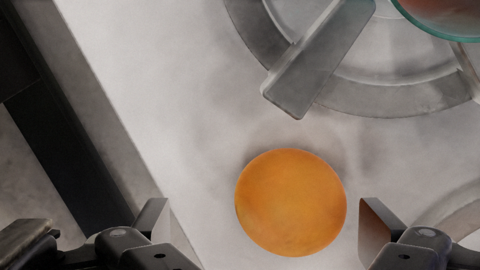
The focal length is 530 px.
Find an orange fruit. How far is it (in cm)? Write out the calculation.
Pixel: (291, 201)
Edges: (234, 202), (346, 202)
Span in the image = 346 − 234 = 112 px
Real span ≈ 4.1 cm
Depth = focal length × real span / span in the image = 530 × 4.1 / 112 = 19.4 cm
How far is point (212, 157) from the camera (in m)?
0.218
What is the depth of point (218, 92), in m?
0.209
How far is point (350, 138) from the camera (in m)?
0.214
